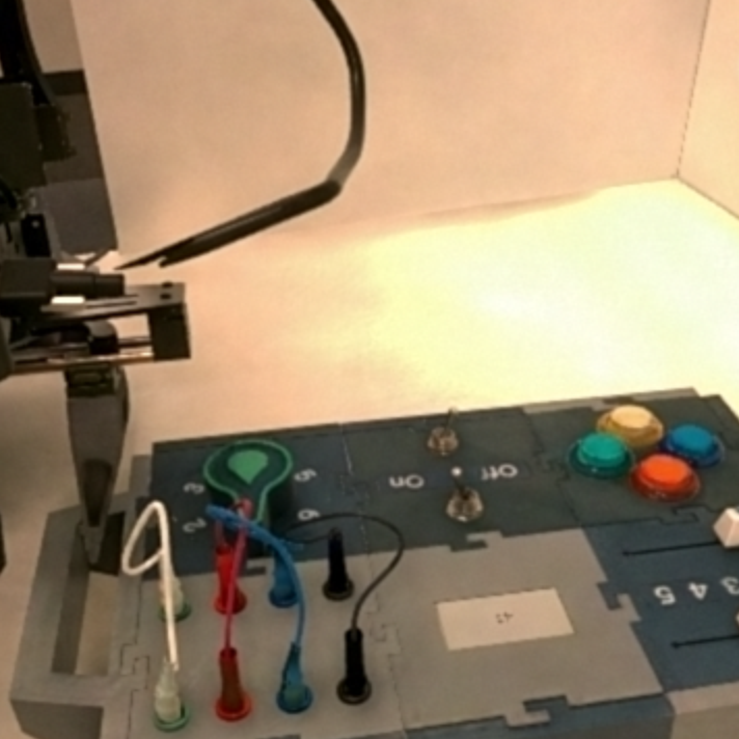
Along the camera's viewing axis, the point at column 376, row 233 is 965 millimeters out.
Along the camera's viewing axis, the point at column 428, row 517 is 443 millimeters out.
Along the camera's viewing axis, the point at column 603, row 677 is 354 millimeters out.
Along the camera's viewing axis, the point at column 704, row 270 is 865 millimeters out.
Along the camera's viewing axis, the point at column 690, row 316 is 791 millimeters out.
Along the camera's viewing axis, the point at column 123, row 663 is 370 millimeters out.
